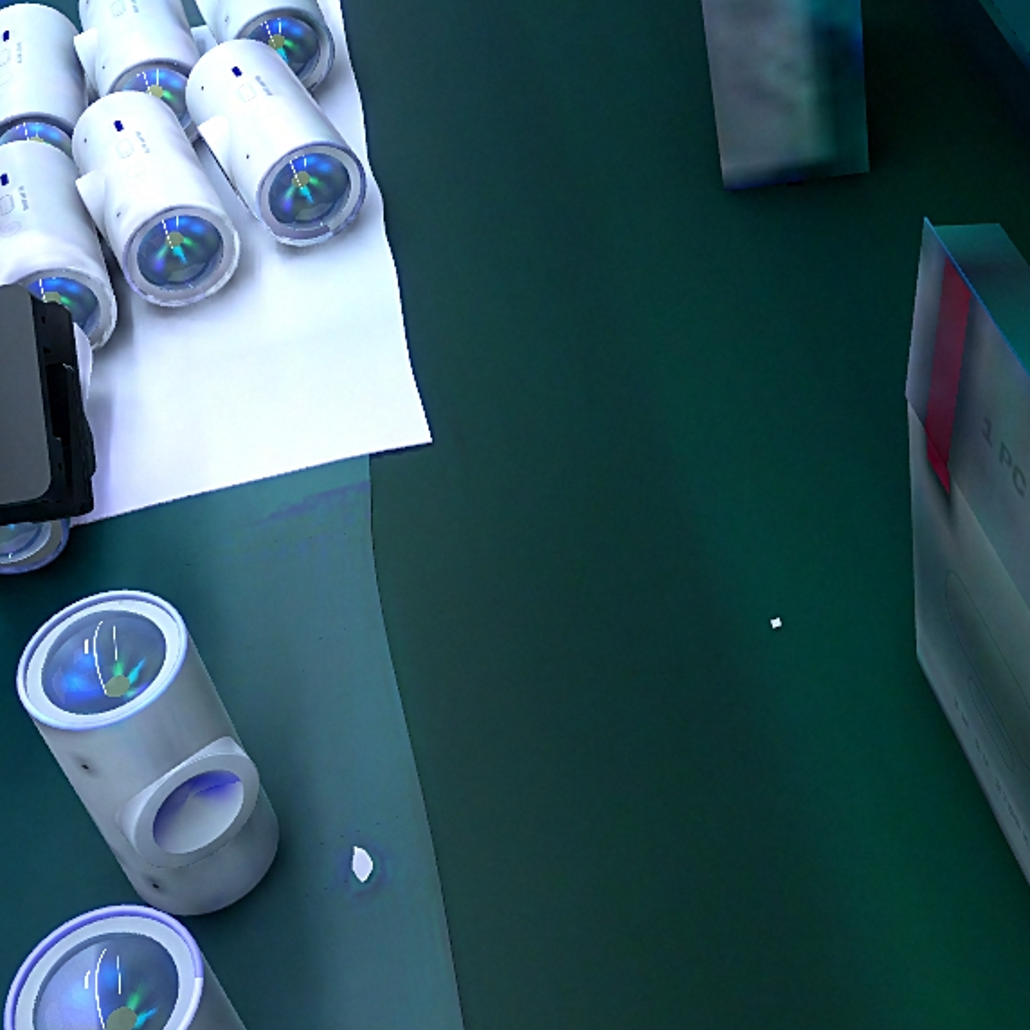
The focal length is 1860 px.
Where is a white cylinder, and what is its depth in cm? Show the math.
Pixel: (72, 677)
Edges: (79, 797), (224, 710)
Size in the image = √((224 - 79)² + (797 - 710)²) = 169 px
True size ≈ 4.7 cm
Distance = focal length × true size / size in the image = 1860 × 4.7 / 169 = 51.7 cm
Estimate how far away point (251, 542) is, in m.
0.661
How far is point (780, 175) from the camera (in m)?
0.741
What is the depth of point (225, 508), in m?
0.675
